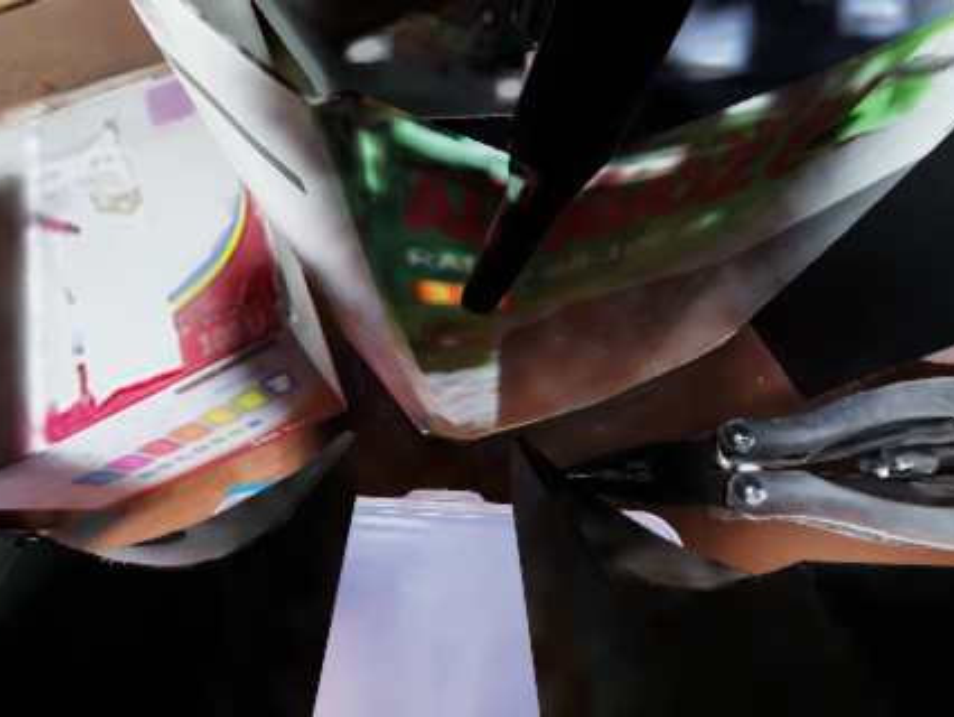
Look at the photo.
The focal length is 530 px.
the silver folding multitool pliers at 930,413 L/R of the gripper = right
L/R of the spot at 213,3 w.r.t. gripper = left
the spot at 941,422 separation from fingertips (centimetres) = 17
